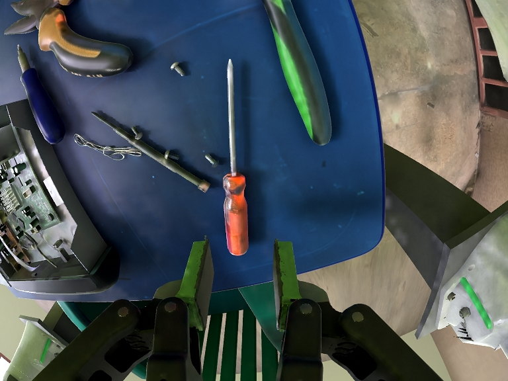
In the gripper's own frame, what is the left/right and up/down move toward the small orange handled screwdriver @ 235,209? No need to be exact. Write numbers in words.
One centimetre left, then one centimetre up.
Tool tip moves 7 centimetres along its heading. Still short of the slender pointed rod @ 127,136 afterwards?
No.
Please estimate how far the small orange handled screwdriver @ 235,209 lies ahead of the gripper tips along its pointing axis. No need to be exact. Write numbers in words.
Three centimetres.
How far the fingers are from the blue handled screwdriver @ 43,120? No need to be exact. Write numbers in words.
Sixteen centimetres.
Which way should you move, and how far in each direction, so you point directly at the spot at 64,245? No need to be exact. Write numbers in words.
Nineteen centimetres left, then five centimetres down.
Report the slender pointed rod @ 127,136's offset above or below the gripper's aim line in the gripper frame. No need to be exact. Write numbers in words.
Six centimetres up.
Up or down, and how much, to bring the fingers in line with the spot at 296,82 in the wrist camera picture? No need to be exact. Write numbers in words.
Nine centimetres up.
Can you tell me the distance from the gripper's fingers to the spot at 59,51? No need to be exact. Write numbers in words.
Seventeen centimetres.
